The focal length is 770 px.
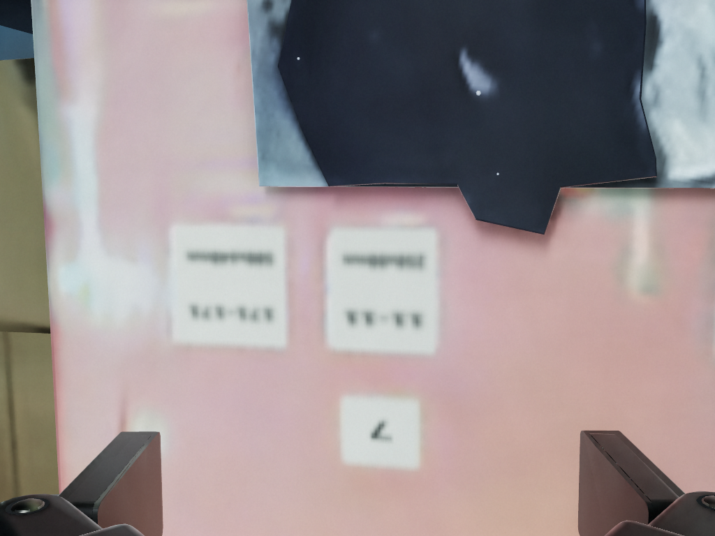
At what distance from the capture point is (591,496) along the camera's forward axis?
0.484 ft

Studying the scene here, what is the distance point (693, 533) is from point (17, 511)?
93 mm

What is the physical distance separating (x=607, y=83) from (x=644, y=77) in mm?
12

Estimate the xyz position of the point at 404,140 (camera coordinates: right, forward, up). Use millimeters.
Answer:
(16, 255, 42)

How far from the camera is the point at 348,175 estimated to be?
0.26 meters

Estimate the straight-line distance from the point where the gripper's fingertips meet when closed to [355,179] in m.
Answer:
0.12

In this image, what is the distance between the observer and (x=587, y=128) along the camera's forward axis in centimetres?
24.1

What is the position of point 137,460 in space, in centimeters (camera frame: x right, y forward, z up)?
(-4.0, 13.9, -3.5)

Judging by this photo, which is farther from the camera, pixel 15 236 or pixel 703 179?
pixel 15 236

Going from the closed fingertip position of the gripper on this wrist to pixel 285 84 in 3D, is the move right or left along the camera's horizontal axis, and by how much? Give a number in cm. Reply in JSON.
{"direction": "left", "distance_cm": 2.7}

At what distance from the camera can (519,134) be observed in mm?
246

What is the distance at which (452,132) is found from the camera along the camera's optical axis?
9.88 inches

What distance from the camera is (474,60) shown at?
247mm

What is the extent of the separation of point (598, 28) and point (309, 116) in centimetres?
9.7

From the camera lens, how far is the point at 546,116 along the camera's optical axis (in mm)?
243

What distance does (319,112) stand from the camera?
0.26 m

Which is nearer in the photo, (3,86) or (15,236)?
(3,86)

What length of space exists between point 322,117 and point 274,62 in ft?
0.09

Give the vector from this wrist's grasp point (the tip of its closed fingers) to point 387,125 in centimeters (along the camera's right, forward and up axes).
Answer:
(0.8, 8.6, 8.9)

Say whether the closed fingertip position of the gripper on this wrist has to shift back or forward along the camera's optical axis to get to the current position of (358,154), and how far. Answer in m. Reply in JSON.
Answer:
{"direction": "forward", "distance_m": 0.090}

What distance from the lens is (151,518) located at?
0.15 meters

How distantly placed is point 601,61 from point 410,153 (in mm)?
66

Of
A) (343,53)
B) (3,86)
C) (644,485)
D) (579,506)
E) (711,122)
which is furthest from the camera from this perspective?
(3,86)

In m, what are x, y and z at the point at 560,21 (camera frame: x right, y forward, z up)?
(0.063, 0.239, 0.077)

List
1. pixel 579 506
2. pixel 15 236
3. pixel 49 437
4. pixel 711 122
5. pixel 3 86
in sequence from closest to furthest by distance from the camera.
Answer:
pixel 579 506 < pixel 711 122 < pixel 3 86 < pixel 15 236 < pixel 49 437

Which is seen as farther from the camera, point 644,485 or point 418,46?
point 418,46
